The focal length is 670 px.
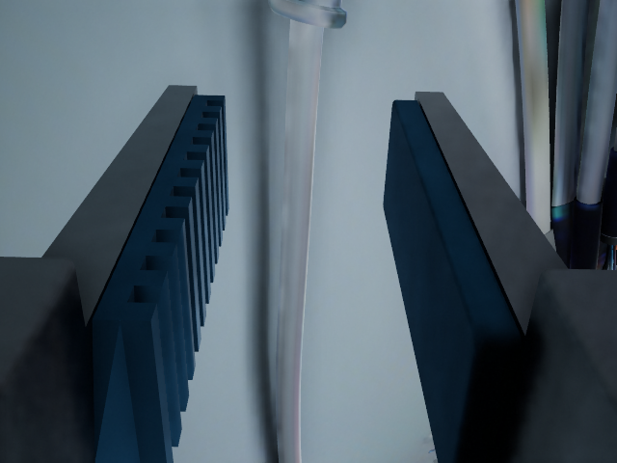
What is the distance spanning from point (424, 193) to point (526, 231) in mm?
11

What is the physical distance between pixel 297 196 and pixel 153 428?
10.5 centimetres

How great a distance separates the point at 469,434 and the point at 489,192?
0.023m

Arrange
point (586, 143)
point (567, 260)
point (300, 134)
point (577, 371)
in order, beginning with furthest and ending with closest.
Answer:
1. point (567, 260)
2. point (586, 143)
3. point (300, 134)
4. point (577, 371)

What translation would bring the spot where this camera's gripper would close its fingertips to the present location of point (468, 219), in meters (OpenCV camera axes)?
(0.014, 0.010, -0.032)

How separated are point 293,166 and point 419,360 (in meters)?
0.090

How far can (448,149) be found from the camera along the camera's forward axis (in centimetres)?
6.9

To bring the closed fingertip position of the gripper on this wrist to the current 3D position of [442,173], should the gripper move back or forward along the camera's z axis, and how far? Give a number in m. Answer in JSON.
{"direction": "back", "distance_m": 0.024}

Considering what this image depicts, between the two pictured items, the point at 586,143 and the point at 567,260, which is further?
the point at 567,260

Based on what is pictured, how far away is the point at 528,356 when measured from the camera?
0.138 ft

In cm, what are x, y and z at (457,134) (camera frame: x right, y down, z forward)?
(1.6, -1.1, 7.3)

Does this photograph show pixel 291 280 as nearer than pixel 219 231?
No

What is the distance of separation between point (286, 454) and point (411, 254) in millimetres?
141

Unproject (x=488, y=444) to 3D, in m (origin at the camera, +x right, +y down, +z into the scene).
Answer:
(0.013, 0.015, 0.048)

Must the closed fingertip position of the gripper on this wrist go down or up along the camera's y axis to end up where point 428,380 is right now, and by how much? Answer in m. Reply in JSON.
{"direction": "down", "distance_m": 0.024}

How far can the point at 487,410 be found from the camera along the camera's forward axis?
0.046 metres

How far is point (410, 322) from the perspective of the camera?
6.8cm

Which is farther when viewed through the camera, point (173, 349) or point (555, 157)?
point (555, 157)

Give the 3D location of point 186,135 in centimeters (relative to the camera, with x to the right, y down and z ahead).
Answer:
(-1.3, -1.0, 7.2)

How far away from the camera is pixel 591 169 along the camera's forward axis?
19.4 cm

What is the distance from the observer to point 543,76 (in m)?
0.179

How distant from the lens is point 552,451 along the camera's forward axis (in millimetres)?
38

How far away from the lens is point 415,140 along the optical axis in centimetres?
7.3

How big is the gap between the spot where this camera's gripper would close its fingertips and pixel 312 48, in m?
0.050

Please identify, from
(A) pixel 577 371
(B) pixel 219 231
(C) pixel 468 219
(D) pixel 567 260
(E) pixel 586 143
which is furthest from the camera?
(D) pixel 567 260

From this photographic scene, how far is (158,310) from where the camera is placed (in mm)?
48

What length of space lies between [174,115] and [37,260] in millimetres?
39
